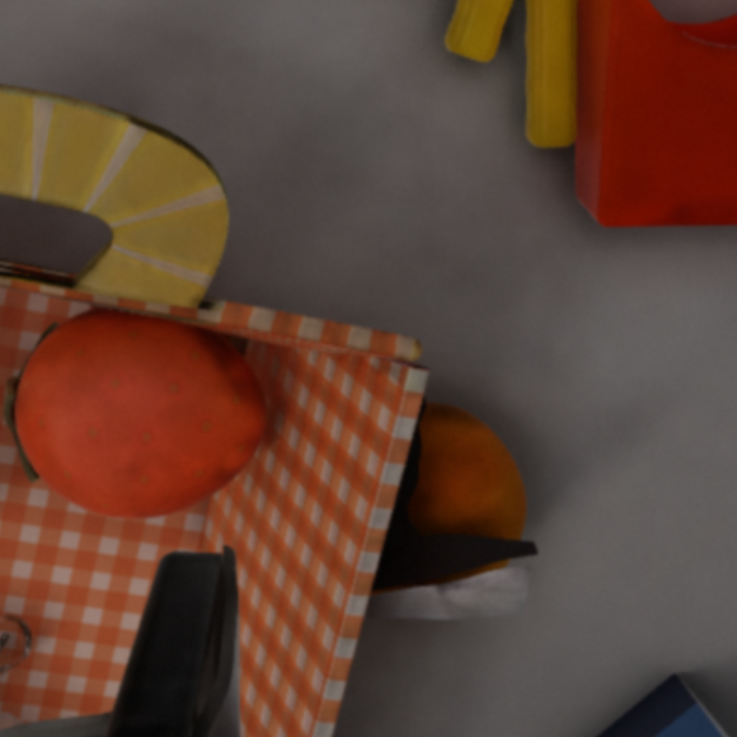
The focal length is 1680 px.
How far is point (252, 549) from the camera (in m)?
0.426
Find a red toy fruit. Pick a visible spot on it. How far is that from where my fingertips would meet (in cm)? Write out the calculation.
Where the fingertips would meet: pixel (668, 582), depth ≈ 17.1 cm
Red toy fruit: pixel (201, 421), depth ≈ 39.0 cm
Forward = object depth - fingertip depth = 39.0 - 17.1 = 21.9 cm
Right of the fingertips ≈ -7.6 cm
Down from the fingertips ≈ -1.4 cm
Total distance = √(forward² + right² + down²) = √(21.9² + (-7.6)² + (-1.4)²) = 23.2 cm
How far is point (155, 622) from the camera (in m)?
0.138
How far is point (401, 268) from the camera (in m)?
0.457
